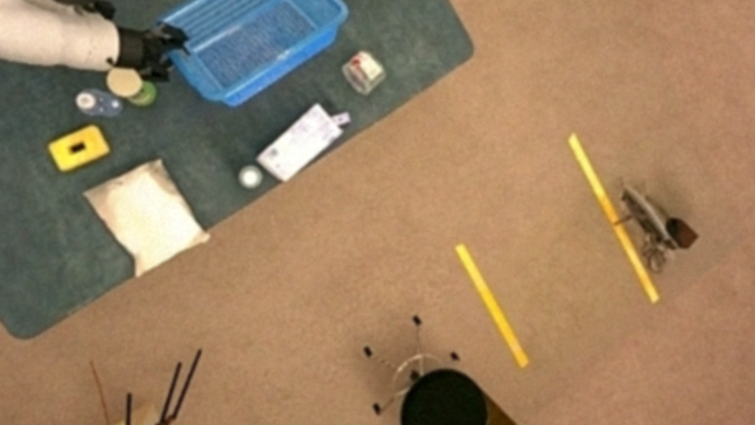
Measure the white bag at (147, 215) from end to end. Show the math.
Actual size ≈ 23.2 cm
Edge pixels: (122, 175), (172, 255)
Size in the image = √((172 - 122)² + (255 - 175)²) = 94 px
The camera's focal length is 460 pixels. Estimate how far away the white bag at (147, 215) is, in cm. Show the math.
Distance = focal length · actual size / size in the image = 460 · 23.2 / 94 = 113.5 cm
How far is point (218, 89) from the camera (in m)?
1.000
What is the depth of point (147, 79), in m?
0.909
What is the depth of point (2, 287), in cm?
109.5
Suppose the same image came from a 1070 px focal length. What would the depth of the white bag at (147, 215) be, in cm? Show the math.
Distance = focal length · actual size / size in the image = 1070 · 23.2 / 94 = 264.1 cm
